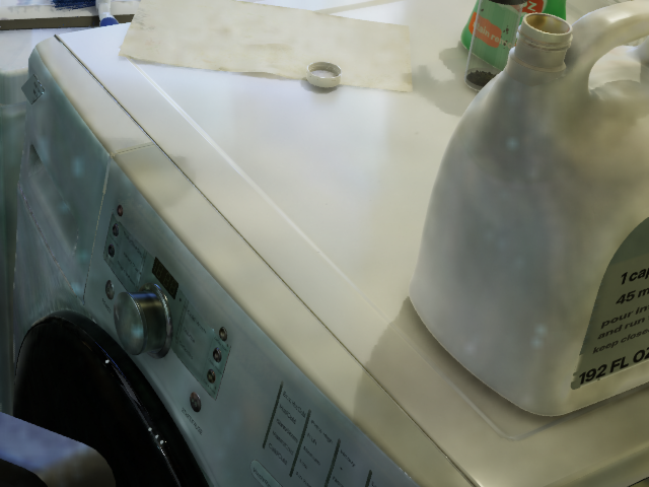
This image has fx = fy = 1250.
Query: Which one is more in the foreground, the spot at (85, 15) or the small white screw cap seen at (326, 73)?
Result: The small white screw cap seen at (326, 73)
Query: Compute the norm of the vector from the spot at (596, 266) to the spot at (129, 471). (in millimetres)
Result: 446 mm
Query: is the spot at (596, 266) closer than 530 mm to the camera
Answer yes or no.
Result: No
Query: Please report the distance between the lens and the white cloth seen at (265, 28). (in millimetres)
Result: 1262 mm
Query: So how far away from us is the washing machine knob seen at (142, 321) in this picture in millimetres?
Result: 963 mm
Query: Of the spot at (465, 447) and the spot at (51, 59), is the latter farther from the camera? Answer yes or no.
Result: Yes
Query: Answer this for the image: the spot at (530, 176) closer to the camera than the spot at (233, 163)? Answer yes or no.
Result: Yes
